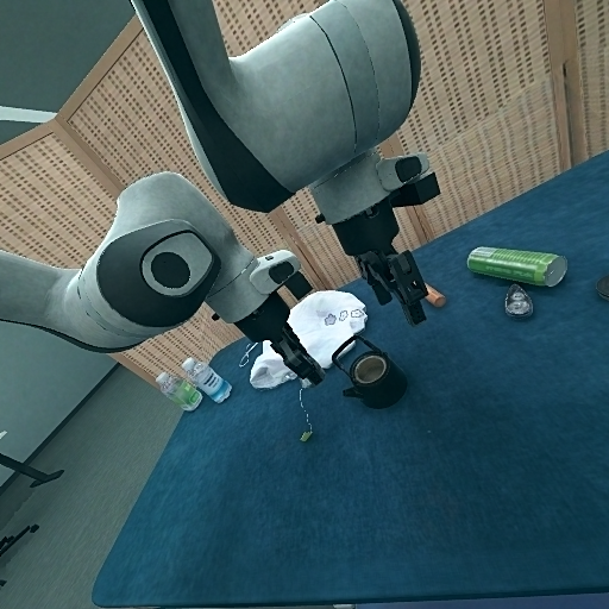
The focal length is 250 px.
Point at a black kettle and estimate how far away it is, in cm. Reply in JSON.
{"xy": [369, 377], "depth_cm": 49.7}
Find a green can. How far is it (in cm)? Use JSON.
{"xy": [538, 264], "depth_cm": 41.9}
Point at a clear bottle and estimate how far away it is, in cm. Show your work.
Location: (211, 383)
Edge pixels: (193, 367), (226, 398)
Span in pixels = sqrt((226 - 193)**2 + (398 - 367)**2) = 45 px
Actual span ~ 13.3 cm
Distance from the camera = focal length * actual span / span in pixels = 250 * 13.3 / 45 = 73.9 cm
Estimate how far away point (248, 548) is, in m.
0.387
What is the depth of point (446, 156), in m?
0.900
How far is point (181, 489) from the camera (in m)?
0.563
